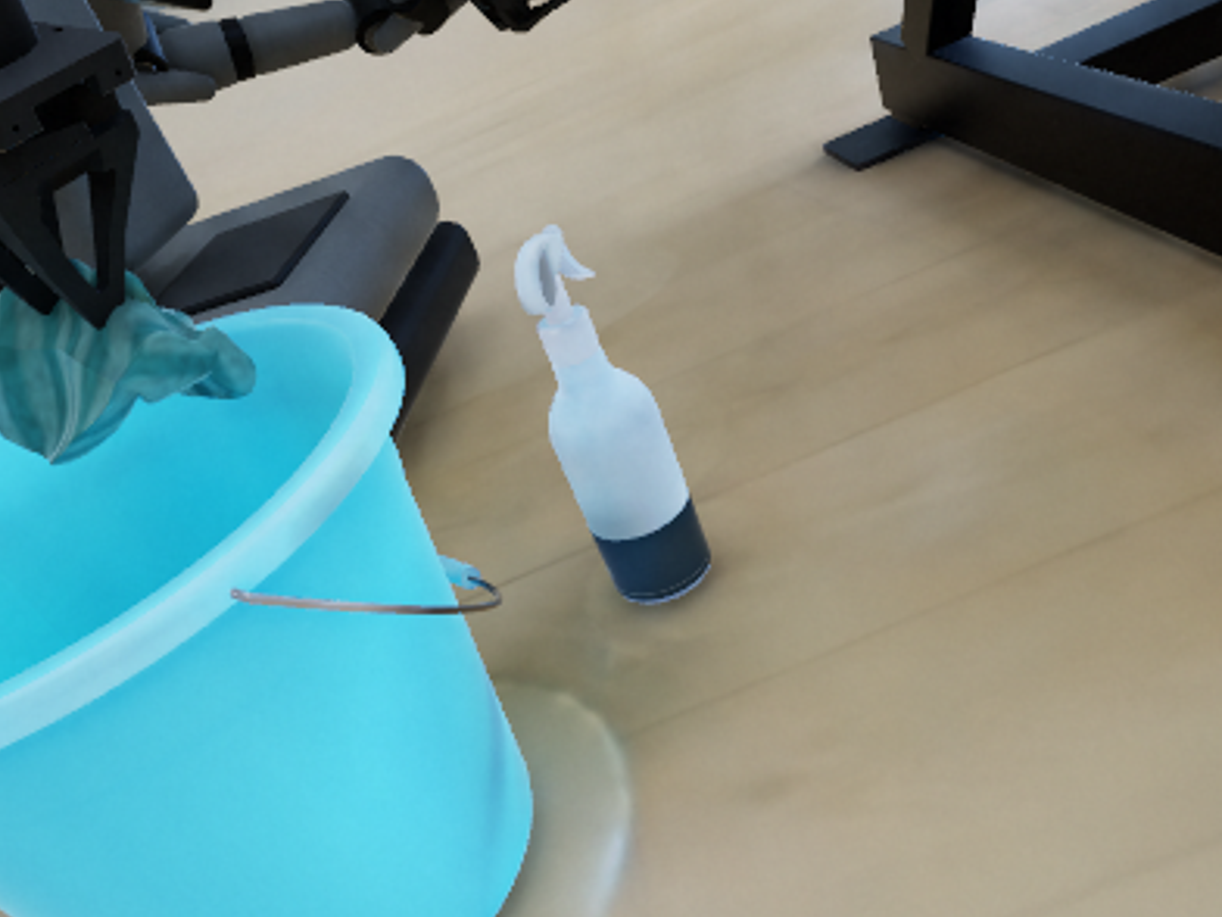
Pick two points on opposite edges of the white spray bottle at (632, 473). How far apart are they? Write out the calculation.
Physical span ≈ 6.6 cm
Endpoints: (576, 496), (675, 457)
Span in the image = sqrt((675 - 576)^2 + (496 - 457)^2) = 106 px
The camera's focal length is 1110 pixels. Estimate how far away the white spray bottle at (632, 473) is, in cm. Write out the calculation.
Depth = focal length * physical span / span in the image = 1110 * 6.6 / 106 = 69.1 cm
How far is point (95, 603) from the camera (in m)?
0.64
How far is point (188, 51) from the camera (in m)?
1.20
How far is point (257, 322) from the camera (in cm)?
57.8
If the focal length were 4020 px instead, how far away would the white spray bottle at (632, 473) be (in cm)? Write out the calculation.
Depth = focal length * physical span / span in the image = 4020 * 6.6 / 106 = 250.3 cm
